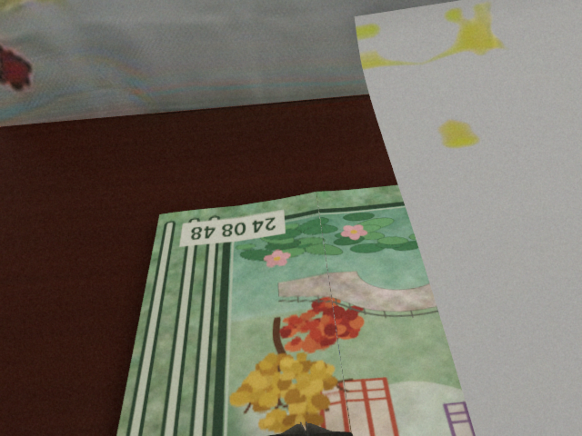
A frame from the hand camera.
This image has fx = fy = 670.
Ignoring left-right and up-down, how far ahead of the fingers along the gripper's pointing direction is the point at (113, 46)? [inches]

8.2 inches from the fingertips.

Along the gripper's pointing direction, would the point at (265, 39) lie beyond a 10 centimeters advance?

Yes.

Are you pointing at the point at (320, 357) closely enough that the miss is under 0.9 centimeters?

No.

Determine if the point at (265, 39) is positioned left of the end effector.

Yes.

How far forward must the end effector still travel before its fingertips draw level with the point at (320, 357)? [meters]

It's 0.023 meters.

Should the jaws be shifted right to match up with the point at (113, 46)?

No.

